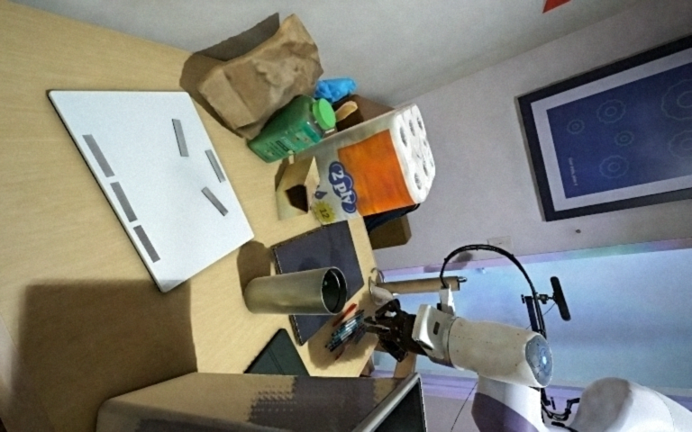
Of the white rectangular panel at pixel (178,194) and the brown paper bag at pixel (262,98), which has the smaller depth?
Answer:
The white rectangular panel
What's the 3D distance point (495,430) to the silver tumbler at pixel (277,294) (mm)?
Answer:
Around 410 millimetres
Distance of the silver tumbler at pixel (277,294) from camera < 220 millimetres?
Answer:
No
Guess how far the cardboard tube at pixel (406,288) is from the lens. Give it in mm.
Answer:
Around 960 millimetres
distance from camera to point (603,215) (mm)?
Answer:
Around 1327 millimetres
